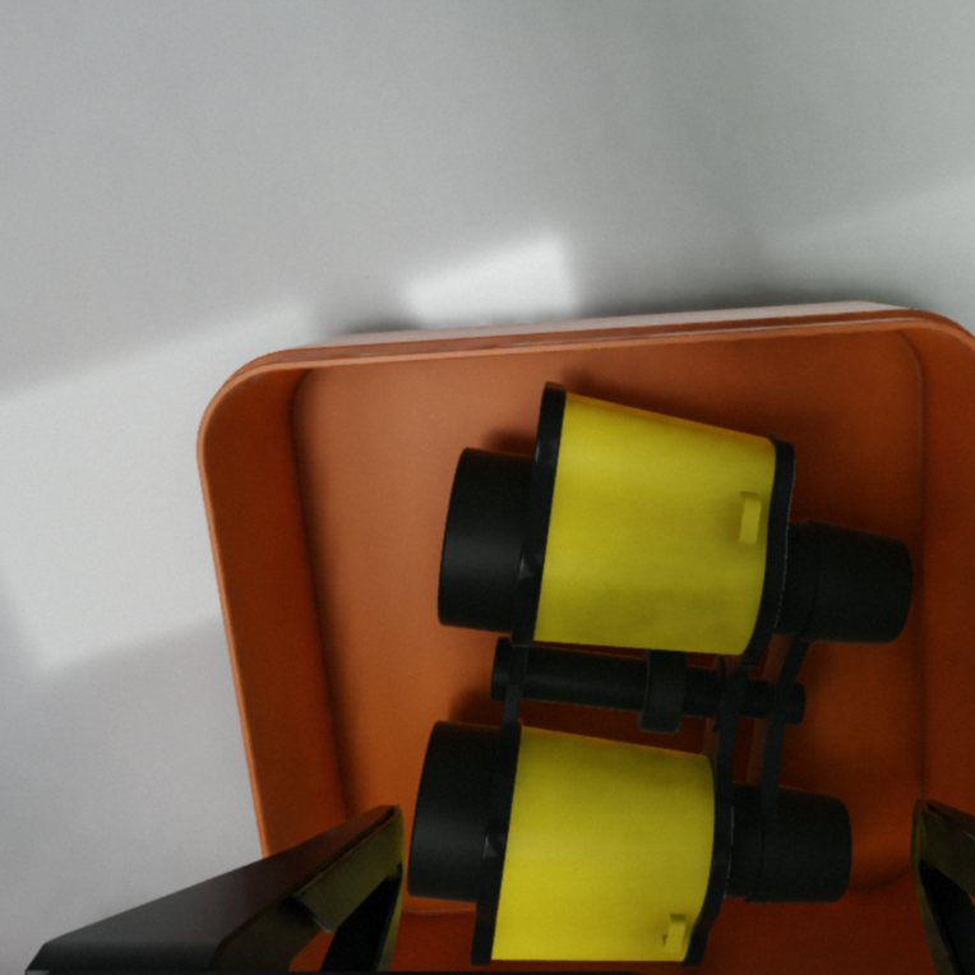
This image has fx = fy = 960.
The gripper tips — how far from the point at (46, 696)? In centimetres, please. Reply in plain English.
Distance from the claw tips to the point at (46, 696) is estimated at 20.7 centimetres.
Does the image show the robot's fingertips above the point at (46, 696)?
No.
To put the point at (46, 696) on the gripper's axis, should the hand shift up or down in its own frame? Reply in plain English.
For pointing at the point at (46, 696), the required vertical shift in gripper coordinates is down.
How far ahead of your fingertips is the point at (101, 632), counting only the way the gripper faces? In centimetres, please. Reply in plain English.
Along where the gripper points, the separation between its tips and the point at (101, 632) is 10.2 centimetres.
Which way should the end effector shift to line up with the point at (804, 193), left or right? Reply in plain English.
Compared with the jaws, the point at (804, 193) is off to the right.
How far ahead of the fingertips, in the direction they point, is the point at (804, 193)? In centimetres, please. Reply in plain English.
Measured along the approach axis, the fingertips are short of the point at (804, 193) by 10.3 centimetres.
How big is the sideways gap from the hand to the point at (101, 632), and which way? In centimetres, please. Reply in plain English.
In the left-right direction, the point at (101, 632) is displaced from the claw by 16.1 centimetres left.
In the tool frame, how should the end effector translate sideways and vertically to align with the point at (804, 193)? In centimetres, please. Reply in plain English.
The sideways and vertical offset from the gripper's axis to the point at (804, 193) is 4.1 centimetres right and 12.6 centimetres up.
